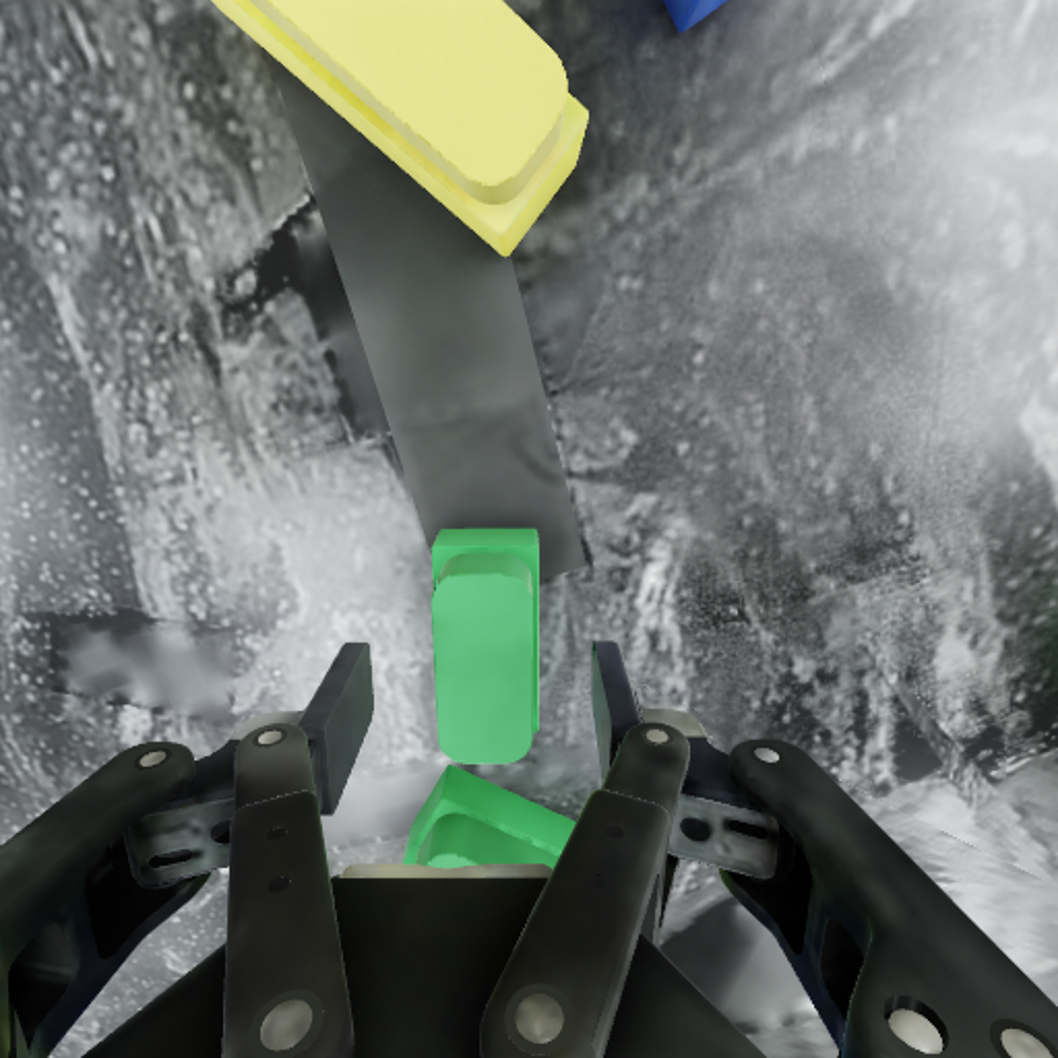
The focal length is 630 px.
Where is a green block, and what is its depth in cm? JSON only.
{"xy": [472, 668], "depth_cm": 17.3}
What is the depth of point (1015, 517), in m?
0.20
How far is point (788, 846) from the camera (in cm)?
10.8
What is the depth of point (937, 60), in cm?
16.5
